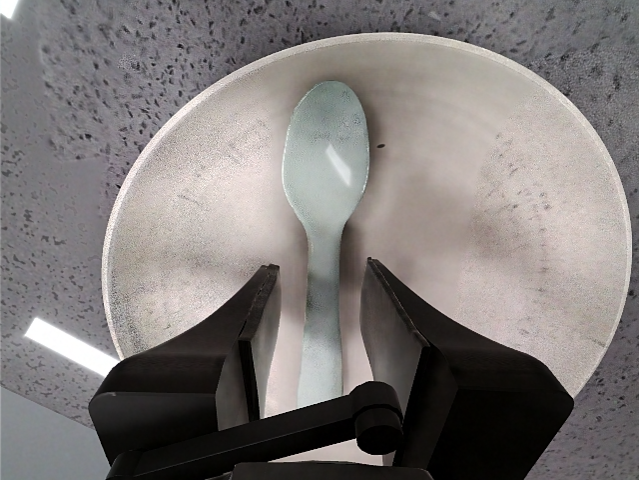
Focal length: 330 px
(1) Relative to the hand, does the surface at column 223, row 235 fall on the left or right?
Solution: left
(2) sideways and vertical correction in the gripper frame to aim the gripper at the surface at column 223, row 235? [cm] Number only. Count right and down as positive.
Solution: [-4.1, -1.8]
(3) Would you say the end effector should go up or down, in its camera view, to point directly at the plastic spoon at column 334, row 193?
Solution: up
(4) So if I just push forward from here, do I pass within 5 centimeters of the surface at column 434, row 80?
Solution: No.
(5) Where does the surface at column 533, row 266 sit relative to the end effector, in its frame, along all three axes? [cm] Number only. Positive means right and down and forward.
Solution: [+9.2, -0.3, +1.4]
